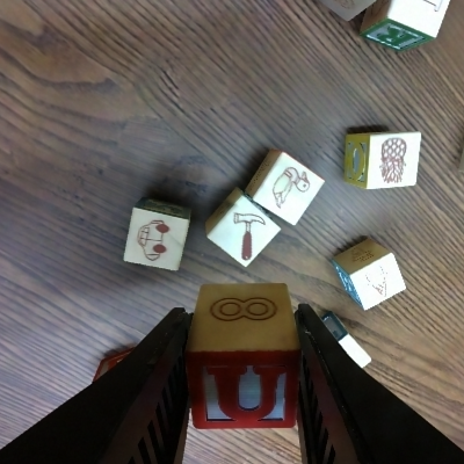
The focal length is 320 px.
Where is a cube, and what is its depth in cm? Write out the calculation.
Position in the image: (244, 355)
Edge pixels: (184, 356), (301, 356)
Size in the image = 301 - 184 = 117 px
Real size ≈ 2.9 cm
Distance from the camera = focal length * real size / size in the image = 320 * 2.9 / 117 = 7.9 cm
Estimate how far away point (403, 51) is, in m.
0.188
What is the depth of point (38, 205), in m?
0.182
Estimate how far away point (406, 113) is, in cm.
19.9
